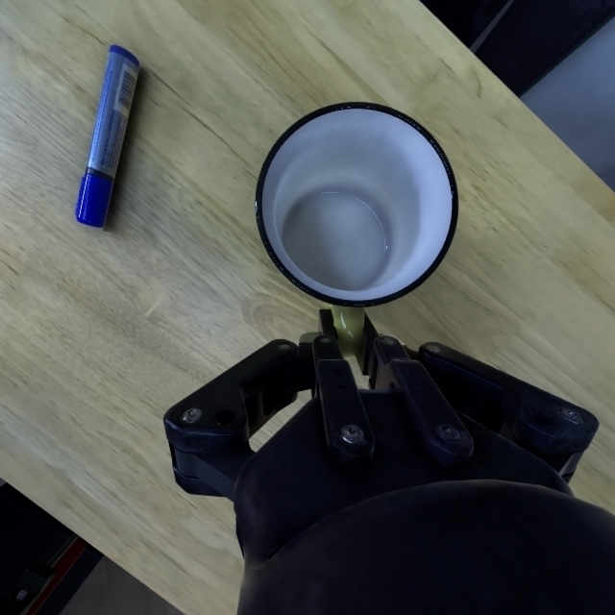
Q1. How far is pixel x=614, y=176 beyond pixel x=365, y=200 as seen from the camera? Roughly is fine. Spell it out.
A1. Nineteen inches.

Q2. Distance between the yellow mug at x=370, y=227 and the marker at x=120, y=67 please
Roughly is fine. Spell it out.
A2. Eight inches.

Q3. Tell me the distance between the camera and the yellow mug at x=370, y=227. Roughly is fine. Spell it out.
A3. Eight inches.

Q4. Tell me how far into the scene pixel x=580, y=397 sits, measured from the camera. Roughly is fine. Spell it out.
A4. Ten inches.

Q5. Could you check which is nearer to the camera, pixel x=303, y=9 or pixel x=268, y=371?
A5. Pixel x=268, y=371.

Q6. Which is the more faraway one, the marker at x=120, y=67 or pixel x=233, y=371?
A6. The marker at x=120, y=67.

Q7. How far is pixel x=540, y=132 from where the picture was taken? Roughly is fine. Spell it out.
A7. Nine inches.

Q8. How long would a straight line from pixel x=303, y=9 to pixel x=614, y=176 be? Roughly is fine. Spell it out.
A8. Thirty-five inches.

